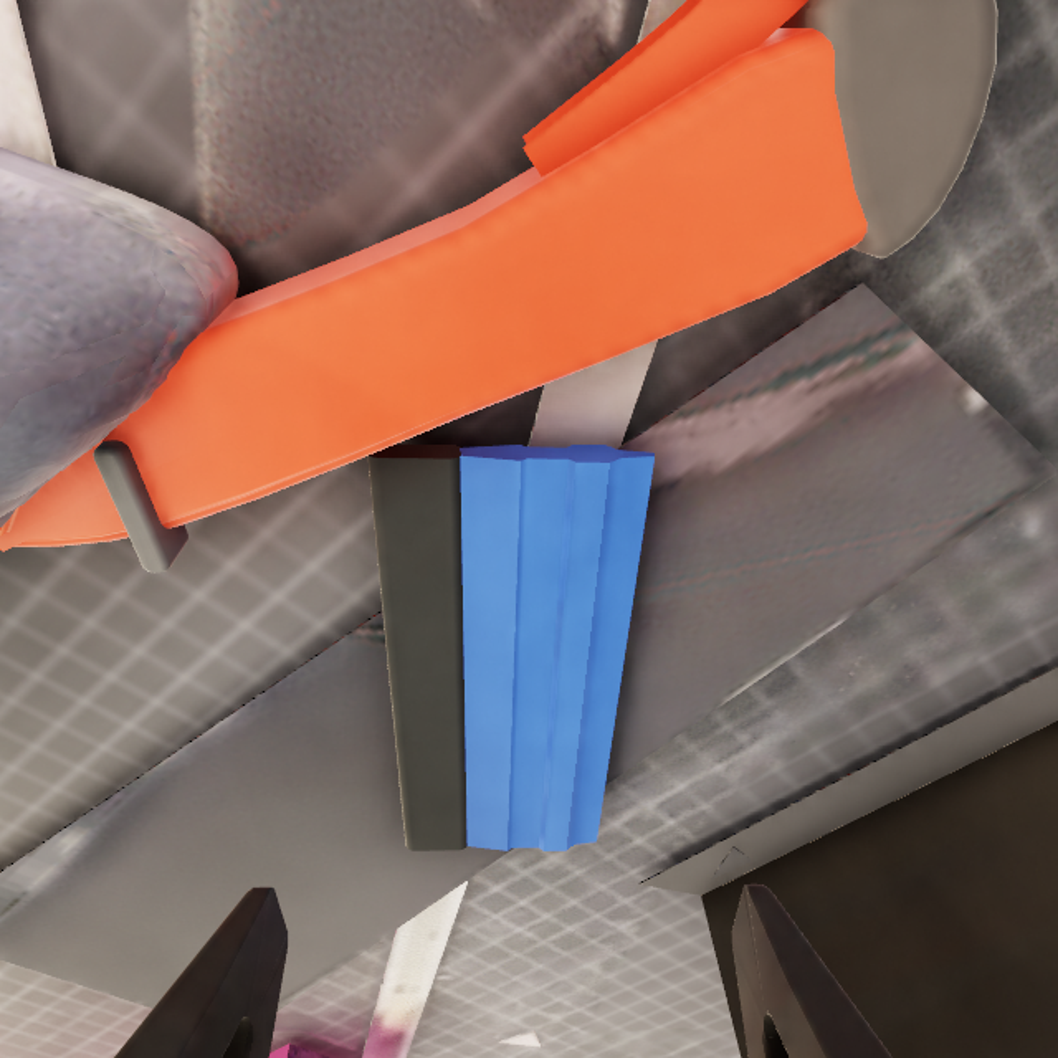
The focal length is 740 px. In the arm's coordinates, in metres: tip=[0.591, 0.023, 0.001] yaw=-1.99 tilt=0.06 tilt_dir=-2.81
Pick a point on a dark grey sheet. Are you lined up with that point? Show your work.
Dark grey sheet: pixel (847, 445)
Spot straight below the gripper: (506, 716)
Gap right in the image ≈ 0.053 m
Gap up in the image ≈ 0.052 m
Image right, in the arm's axes = (cos(yaw), sin(yaw)) = (cos(-1.99), sin(-1.99)) = (-0.407, -0.913)
Image up, in the arm's axes = (-sin(yaw), cos(yaw)) = (0.913, -0.407)
Move = gap right × image right + gap up × image up = 0.053 × (-0.407, -0.913) + 0.052 × (0.913, -0.407) = (0.026, -0.070) m
New position = tip + move = (0.591, 0.023) + (0.026, -0.070) = (0.617, -0.047) m
Distance to move = √(0.026² + (-0.070)²) = 0.075 m
Lined up (within 0.02 m)? 0.075 ≥ 0.02, so no
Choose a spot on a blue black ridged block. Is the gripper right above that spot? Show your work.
Blue black ridged block: pixel (556, 564)
Spot straight below the gripper: (506, 716)
Gap right in the image ≈ 0.009 m
Gap up in the image ≈ 0.035 m
Image right, in the arm's axes = (cos(yaw), sin(yaw)) = (cos(-1.99), sin(-1.99)) = (-0.407, -0.913)
Image up, in the arm's axes = (-sin(yaw), cos(yaw)) = (0.913, -0.407)
Move = gap right × image right + gap up × image up = 0.009 × (-0.407, -0.913) + 0.035 × (0.913, -0.407) = (0.028, -0.022) m
New position = tip + move = (0.591, 0.023) + (0.028, -0.022) = (0.619, 0.001) m
Distance to move = √(0.028² + (-0.022)²) = 0.036 m
Lined up (within 0.02 m)? 0.036 ≥ 0.02, so no
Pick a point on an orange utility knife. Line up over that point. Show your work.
Orange utility knife: pixel (632, 174)
Spot straight below the gripper: (506, 716)
Gap right in the image ≈ 0.014 m
Gap up in the image ≈ 0.094 m
Image right, in the arm's axes = (cos(yaw), sin(yaw)) = (cos(-1.99), sin(-1.99)) = (-0.407, -0.913)
Image up, in the arm's axes = (-sin(yaw), cos(yaw)) = (0.913, -0.407)
Move = gap right × image right + gap up × image up = 0.014 × (-0.407, -0.913) + 0.094 × (0.913, -0.407) = (0.080, -0.051) m
New position = tip + move = (0.591, 0.023) + (0.080, -0.051) = (0.671, -0.028) m
Distance to move = √(0.080² + (-0.051)²) = 0.095 m
Lined up before the move (within 0.02 m)? 0.095 ≥ 0.02, so no
